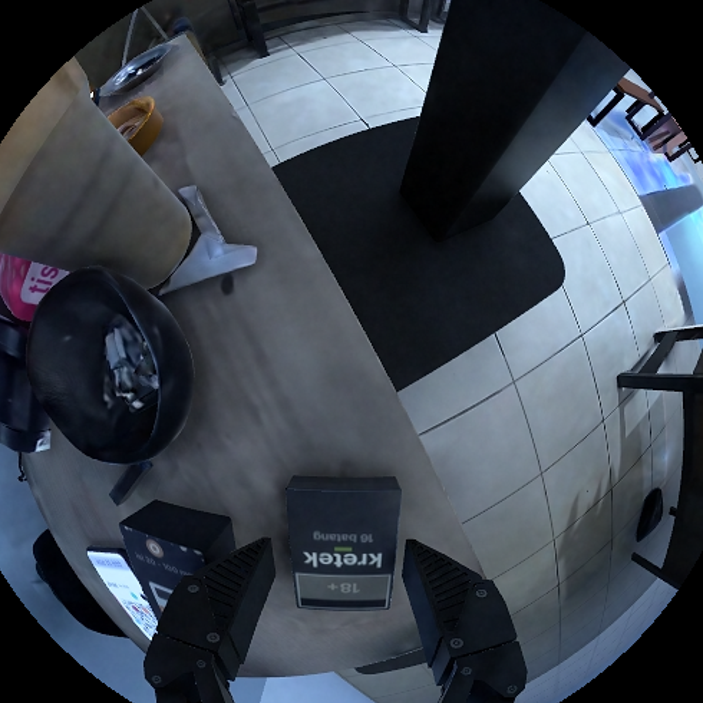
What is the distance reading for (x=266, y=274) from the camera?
5.61 inches

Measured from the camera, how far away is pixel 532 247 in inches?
20.59

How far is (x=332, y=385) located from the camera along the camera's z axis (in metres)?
0.139

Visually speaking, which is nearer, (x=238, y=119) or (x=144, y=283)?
(x=144, y=283)

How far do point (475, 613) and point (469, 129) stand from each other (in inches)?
16.86

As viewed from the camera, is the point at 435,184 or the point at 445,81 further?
the point at 435,184

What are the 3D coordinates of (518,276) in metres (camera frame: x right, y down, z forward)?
(0.362, -0.164, 0.518)

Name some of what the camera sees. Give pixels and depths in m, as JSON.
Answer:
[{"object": "black cigarette pack", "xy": [349, 577], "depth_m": 0.115}, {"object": "white scrap", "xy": [231, 258], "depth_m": 0.137}, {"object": "black ashtray", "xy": [68, 379], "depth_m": 0.099}, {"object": "dark box", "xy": [223, 541], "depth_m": 0.116}]

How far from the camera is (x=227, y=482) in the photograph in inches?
5.33

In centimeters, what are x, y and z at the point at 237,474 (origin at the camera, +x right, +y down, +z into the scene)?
(-6.3, 6.8, 13.6)

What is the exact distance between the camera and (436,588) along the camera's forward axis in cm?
7.9

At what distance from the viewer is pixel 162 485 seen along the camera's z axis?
134mm

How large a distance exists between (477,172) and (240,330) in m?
0.358

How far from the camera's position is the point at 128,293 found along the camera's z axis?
0.304 feet

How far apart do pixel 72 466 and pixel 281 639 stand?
218 millimetres

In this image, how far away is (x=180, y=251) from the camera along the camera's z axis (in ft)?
0.442

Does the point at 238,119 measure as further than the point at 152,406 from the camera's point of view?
Yes

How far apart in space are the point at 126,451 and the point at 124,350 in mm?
54
